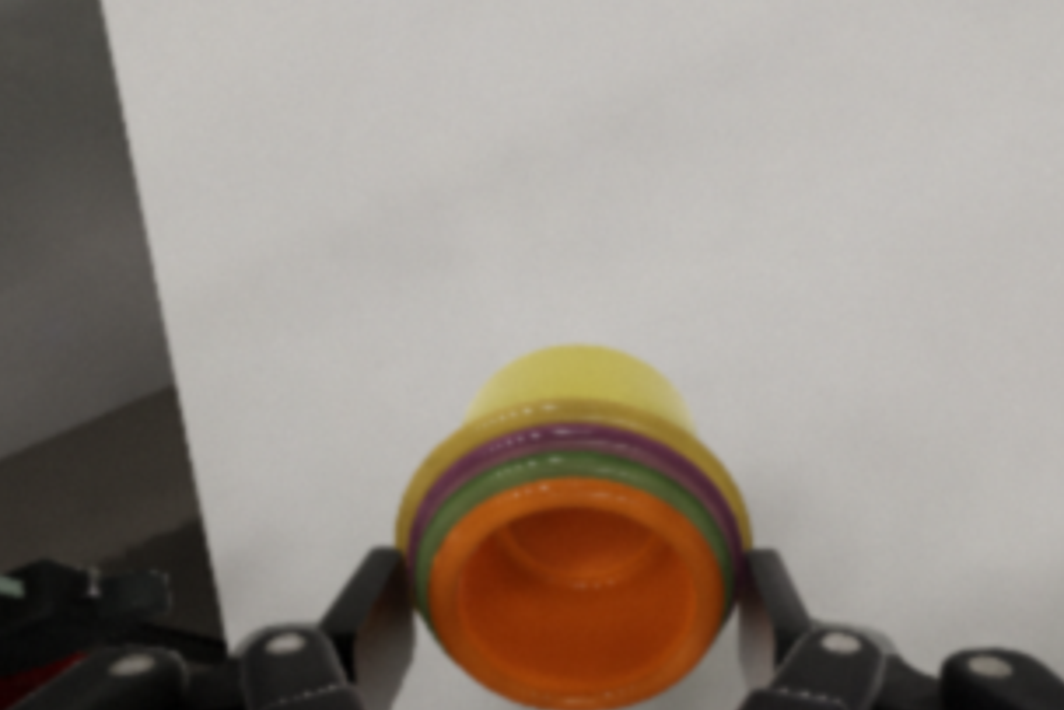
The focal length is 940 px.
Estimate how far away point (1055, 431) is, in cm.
31.6
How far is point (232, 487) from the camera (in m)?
0.368
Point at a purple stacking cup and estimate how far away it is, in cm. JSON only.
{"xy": [705, 494], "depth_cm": 15.7}
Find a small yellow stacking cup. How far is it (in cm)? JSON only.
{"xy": [530, 389], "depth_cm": 17.2}
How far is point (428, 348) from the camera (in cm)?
37.4
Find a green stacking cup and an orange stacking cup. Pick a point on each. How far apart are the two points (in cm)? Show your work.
Green stacking cup: pixel (544, 463), depth ≈ 14.9 cm
Orange stacking cup: pixel (533, 561), depth ≈ 19.0 cm
Difference across the image ≈ 2.2 cm
Depth difference = 19.0 - 14.9 = 4.1 cm
Distance = √(difference across the image² + depth difference²) = √(2.2² + 4.1²) = 4.7 cm
